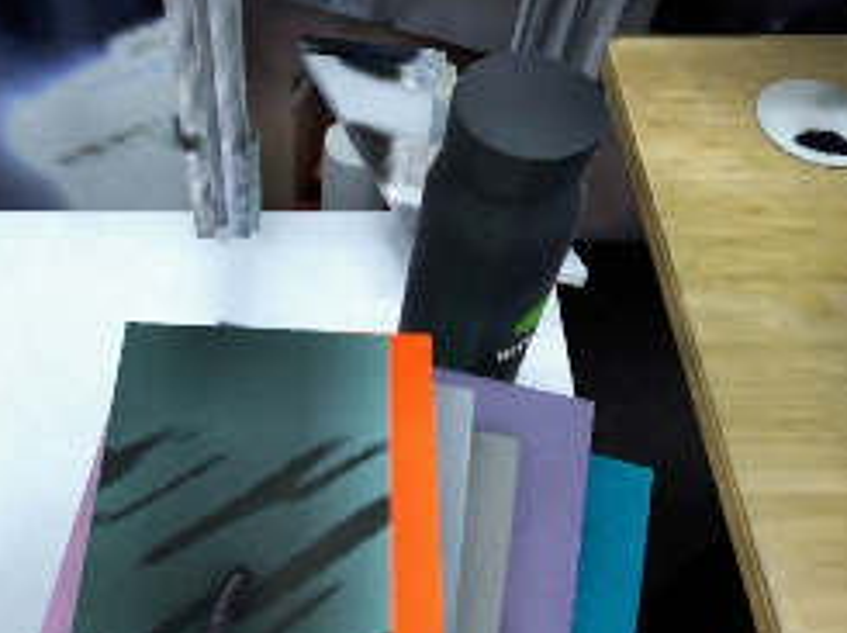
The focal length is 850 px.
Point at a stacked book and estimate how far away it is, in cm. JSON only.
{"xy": [236, 416], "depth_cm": 36.7}
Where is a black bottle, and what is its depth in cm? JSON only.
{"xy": [506, 254], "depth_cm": 39.7}
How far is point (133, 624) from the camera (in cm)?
32.1
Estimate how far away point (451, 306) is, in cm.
44.0
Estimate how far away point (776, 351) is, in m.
0.525
